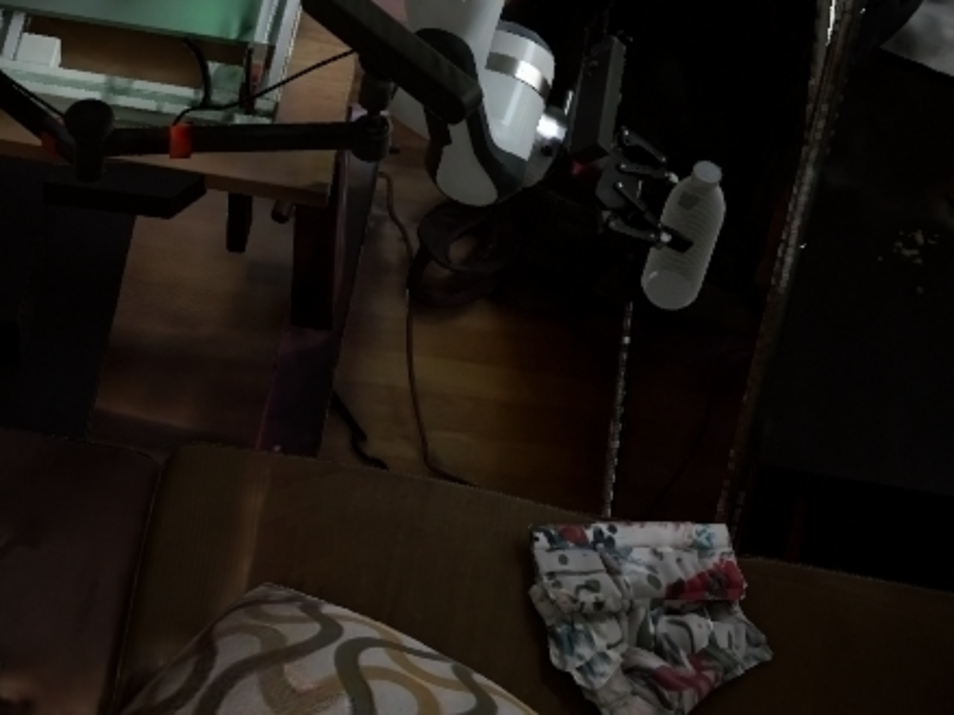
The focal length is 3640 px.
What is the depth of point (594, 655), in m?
3.572
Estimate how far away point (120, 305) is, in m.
4.449
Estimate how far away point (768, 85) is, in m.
4.250
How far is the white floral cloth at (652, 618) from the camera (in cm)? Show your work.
Actual size ≈ 20.2 cm
Opposite edges: (543, 618), (744, 618)
Size in the image = 744 - 543 = 201 px
Depth = focal length * actual size / size in the image = 3640 * 20.2 / 201 = 365.8 cm
